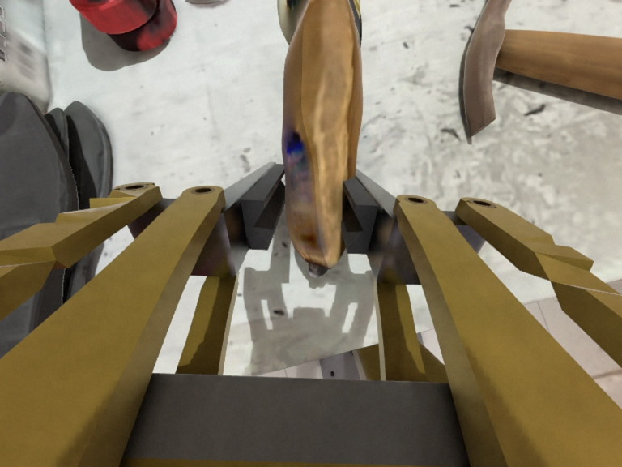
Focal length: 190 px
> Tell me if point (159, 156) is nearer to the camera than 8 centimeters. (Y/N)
N.
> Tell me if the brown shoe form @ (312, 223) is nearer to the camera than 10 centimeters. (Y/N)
Y.
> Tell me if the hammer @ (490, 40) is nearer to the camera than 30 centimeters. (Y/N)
Y.
